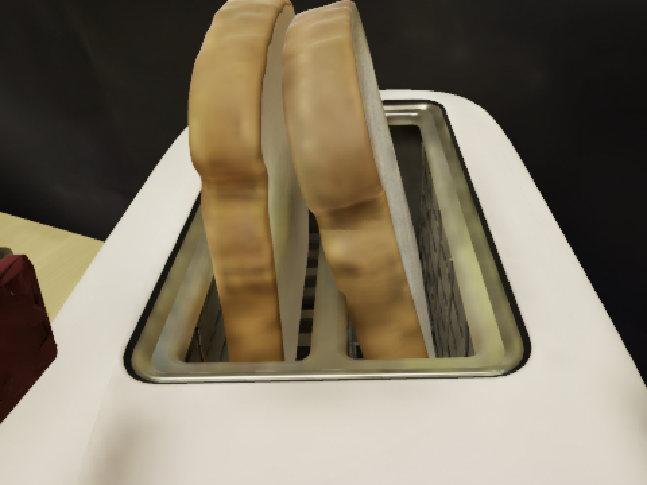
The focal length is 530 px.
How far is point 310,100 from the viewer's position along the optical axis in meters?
0.112

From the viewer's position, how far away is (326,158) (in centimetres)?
11.0

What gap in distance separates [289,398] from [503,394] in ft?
0.133

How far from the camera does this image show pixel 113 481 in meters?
0.091

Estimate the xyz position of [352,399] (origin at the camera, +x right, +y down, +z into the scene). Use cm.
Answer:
(0.6, 3.0, 10.0)

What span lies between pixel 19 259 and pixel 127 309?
0.057 meters

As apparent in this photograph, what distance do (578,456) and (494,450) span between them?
0.046ft

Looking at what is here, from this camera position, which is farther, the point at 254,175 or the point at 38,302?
the point at 254,175

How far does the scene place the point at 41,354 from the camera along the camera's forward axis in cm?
7.5

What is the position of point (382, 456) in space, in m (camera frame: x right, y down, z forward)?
(0.010, 0.037, 0.090)

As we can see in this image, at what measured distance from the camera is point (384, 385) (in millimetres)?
101

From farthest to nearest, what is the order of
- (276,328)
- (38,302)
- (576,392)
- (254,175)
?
(276,328) > (254,175) > (576,392) > (38,302)

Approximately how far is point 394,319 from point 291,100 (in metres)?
0.060

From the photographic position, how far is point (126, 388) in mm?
106

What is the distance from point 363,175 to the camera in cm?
11.0

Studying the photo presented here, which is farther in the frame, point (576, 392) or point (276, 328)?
point (276, 328)

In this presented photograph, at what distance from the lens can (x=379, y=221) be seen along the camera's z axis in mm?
119
